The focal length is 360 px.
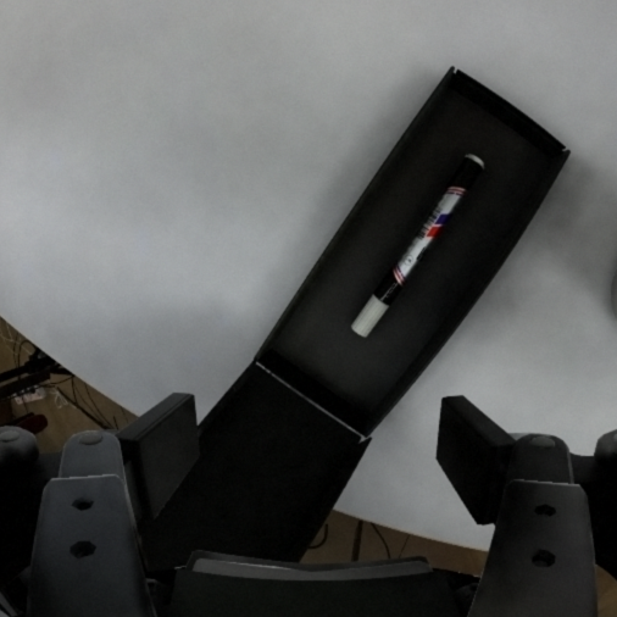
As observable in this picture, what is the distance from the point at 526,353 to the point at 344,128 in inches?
8.39

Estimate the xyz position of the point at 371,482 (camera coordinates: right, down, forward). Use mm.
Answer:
(52, 148, 283)

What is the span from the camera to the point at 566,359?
0.752 feet

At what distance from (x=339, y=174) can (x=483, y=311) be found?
142mm

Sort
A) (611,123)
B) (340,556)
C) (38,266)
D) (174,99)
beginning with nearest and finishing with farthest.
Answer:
(611,123), (174,99), (38,266), (340,556)

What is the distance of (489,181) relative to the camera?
0.22 meters

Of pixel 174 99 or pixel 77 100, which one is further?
pixel 77 100

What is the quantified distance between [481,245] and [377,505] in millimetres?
232

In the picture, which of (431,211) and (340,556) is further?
(340,556)

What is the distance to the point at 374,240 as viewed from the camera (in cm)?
24.8

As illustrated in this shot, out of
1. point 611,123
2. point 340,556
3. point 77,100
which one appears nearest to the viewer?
point 611,123

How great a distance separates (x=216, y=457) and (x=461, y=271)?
20.3cm

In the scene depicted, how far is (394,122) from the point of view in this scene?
23.1 cm

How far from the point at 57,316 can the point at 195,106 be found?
0.27 m

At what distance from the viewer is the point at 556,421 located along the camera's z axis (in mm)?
238

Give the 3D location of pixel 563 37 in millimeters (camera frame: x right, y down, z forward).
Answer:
(203, -215, 181)

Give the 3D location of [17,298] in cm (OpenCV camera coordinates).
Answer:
(-36.4, -0.8, 35.6)

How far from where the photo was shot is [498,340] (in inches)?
9.47

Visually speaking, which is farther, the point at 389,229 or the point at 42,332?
the point at 42,332

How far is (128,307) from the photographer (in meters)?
0.31

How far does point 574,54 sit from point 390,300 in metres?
0.26

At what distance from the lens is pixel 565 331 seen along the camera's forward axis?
0.742ft

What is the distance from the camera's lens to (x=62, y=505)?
0.106 ft
